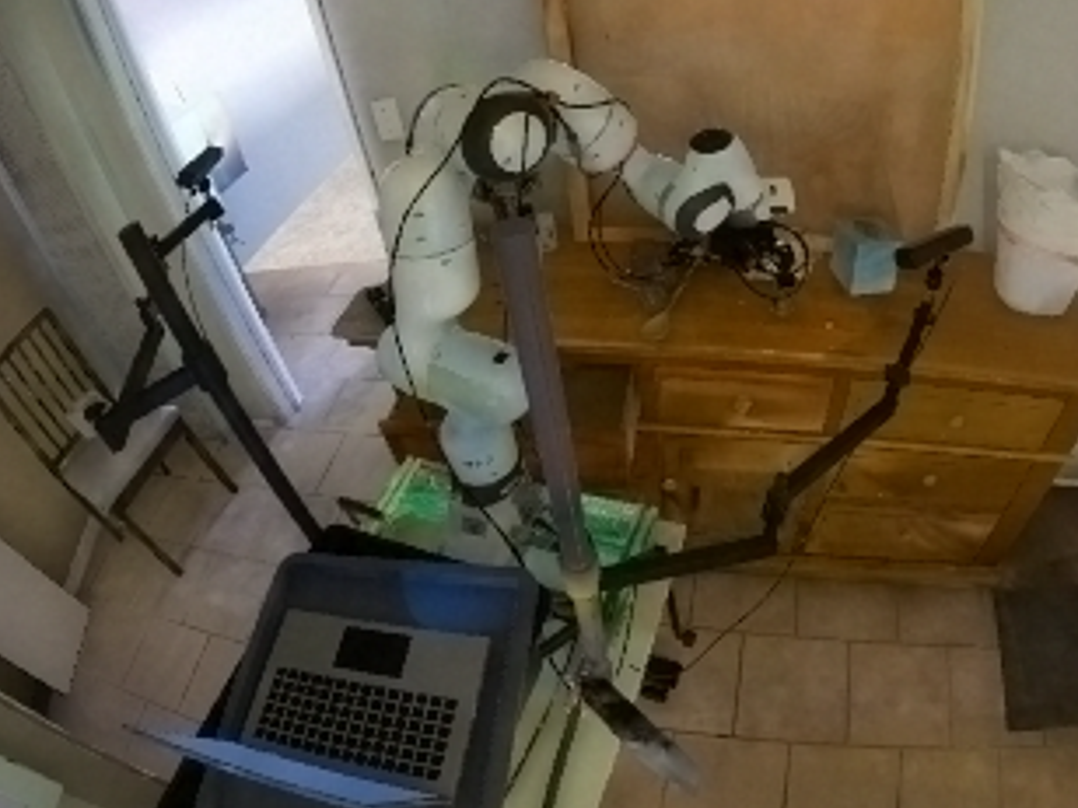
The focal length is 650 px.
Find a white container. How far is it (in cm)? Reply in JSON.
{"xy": [1041, 222], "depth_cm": 98.4}
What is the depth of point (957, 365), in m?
1.105
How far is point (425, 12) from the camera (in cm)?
121.8
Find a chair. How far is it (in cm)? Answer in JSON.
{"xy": [159, 438], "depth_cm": 196.8}
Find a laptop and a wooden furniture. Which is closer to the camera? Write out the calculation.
Laptop: pixel (344, 743), depth ≈ 71.4 cm
Wooden furniture: pixel (673, 393), depth ≈ 139.5 cm
Compare the depths: 71.4 < 139.5
Answer: laptop
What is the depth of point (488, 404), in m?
0.813
